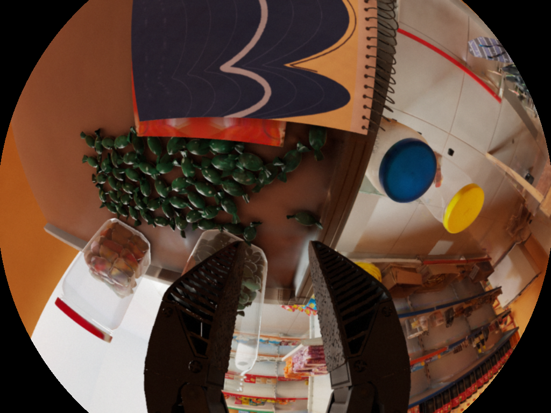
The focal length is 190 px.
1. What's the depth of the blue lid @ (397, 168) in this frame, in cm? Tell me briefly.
Seen from the camera, the blue lid @ (397, 168) lies at a depth of 26.1 cm.
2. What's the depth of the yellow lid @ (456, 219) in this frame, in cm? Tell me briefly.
Seen from the camera, the yellow lid @ (456, 219) lies at a depth of 26.7 cm.
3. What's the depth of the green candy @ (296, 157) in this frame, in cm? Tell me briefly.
Seen from the camera, the green candy @ (296, 157) lies at a depth of 18.4 cm.
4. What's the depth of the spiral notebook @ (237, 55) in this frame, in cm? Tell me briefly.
Seen from the camera, the spiral notebook @ (237, 55) lies at a depth of 10.5 cm.
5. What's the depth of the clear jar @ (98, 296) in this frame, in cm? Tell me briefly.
Seen from the camera, the clear jar @ (98, 296) lies at a depth of 16.7 cm.
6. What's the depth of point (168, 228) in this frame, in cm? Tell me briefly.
Seen from the camera, point (168, 228) lies at a depth of 27.5 cm.
